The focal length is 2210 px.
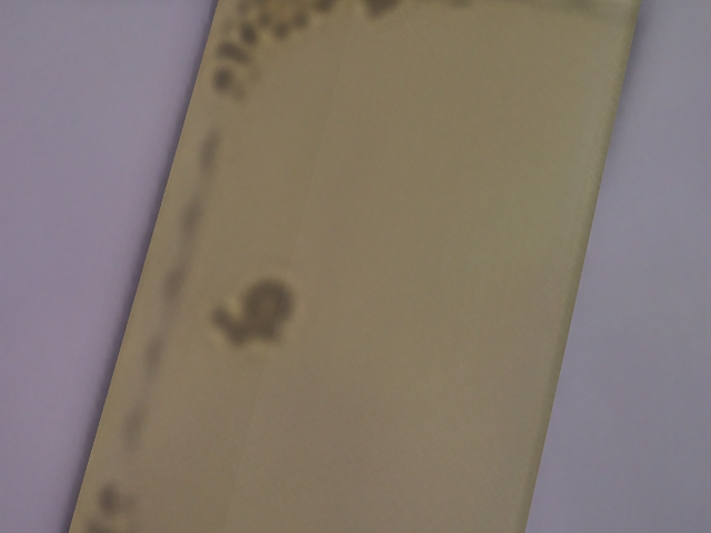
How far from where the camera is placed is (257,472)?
1.447 feet

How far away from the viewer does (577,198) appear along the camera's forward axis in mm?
461

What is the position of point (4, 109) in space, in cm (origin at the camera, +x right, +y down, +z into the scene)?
(-7.4, -3.3, 46.5)

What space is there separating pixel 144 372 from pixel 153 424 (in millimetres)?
11

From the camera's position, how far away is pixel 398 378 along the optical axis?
0.448m

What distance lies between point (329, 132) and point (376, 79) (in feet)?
0.051

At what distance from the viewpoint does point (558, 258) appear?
1.501 feet

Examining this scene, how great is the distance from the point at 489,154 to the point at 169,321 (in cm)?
7.5

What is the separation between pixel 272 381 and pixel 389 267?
0.034 meters

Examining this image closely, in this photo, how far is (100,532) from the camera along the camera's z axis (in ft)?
1.429

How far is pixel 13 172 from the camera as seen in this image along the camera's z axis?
46.1 cm

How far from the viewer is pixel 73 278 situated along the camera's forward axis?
45.5cm

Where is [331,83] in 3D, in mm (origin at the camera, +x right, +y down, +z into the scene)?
(-5, -38, 465)

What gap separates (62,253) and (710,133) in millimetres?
138

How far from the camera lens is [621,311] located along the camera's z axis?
45.6cm

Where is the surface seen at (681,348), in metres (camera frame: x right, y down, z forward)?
(0.067, 0.017, 0.454)

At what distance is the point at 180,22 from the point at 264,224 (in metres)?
0.050

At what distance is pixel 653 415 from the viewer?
450mm
